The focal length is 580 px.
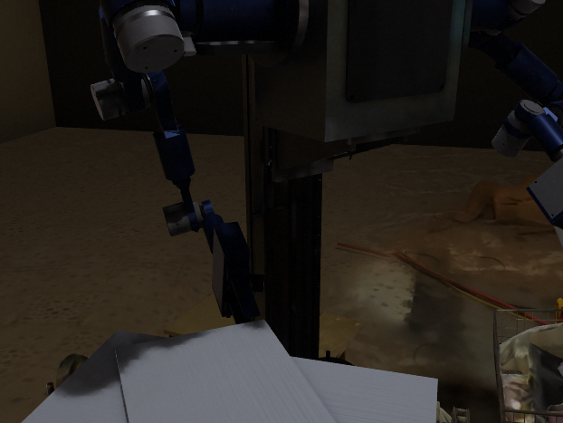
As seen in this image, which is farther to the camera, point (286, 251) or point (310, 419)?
point (286, 251)

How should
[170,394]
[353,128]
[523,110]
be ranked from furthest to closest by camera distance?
[523,110]
[353,128]
[170,394]

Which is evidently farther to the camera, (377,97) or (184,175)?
(184,175)

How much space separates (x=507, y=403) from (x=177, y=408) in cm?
40.2

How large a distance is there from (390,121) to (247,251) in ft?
1.039

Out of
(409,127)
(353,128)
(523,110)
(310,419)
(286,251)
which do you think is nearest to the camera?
(310,419)

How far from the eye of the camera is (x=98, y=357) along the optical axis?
2.818ft

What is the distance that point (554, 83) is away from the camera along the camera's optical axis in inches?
47.03

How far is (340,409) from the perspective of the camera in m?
0.743

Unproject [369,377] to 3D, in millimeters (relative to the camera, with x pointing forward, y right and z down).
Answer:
(809, 123, 232)

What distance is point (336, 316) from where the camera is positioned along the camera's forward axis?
1.952 m

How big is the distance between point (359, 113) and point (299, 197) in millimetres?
382

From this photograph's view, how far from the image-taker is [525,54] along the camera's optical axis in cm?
116.7

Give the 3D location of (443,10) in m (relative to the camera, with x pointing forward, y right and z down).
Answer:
(0.885, 0.246, -0.304)

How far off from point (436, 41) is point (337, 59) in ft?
0.647

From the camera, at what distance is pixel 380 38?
2.706 ft

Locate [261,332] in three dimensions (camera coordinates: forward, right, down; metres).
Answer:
(0.904, -0.032, 0.190)

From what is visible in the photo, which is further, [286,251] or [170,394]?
[286,251]

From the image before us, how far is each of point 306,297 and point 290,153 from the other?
0.389 m

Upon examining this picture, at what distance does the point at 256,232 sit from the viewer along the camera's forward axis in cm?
116.1

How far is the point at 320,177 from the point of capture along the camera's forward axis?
1174mm

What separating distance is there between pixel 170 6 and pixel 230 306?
525 mm

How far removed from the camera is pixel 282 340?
4.213 ft
